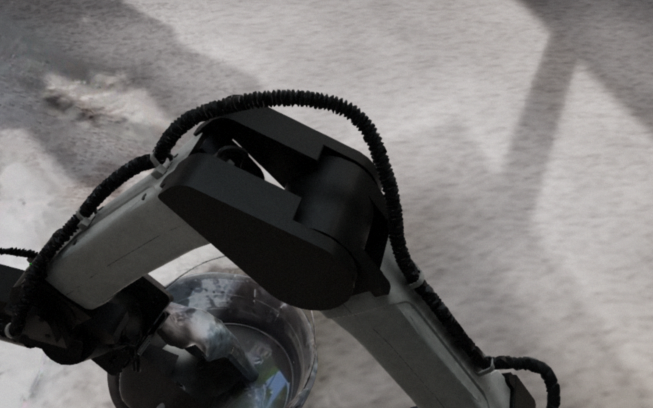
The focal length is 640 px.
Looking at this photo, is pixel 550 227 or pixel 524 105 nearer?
pixel 550 227

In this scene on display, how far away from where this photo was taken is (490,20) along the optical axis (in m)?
2.076

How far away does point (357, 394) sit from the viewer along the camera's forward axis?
1.114m

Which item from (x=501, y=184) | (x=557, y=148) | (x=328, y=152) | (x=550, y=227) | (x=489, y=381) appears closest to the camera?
(x=328, y=152)

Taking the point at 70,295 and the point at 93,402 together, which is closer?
the point at 70,295

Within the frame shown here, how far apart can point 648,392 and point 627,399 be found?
45 millimetres

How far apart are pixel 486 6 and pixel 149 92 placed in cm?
114.3

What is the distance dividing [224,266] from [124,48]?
87.0 cm

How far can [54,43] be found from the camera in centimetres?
184.2

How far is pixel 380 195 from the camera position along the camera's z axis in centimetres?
42.4

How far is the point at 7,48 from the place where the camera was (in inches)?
71.40

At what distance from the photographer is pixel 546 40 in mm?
2003

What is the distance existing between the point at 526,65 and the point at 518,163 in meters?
0.456

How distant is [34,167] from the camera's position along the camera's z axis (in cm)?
147.5

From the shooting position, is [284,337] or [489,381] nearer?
[489,381]

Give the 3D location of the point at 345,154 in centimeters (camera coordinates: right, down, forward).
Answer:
(1.3, -3.2, 41.7)

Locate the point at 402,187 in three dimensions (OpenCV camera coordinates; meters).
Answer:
(0.177, -0.037, 1.493)

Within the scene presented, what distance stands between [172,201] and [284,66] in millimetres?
1509

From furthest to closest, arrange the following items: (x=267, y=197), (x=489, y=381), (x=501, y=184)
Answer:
(x=501, y=184) → (x=489, y=381) → (x=267, y=197)

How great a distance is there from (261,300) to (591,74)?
4.378ft

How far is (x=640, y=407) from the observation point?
1.123 m

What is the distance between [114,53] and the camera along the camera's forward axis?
182.4 centimetres

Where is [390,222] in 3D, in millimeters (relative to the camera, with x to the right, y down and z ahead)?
(39, 11, 399)
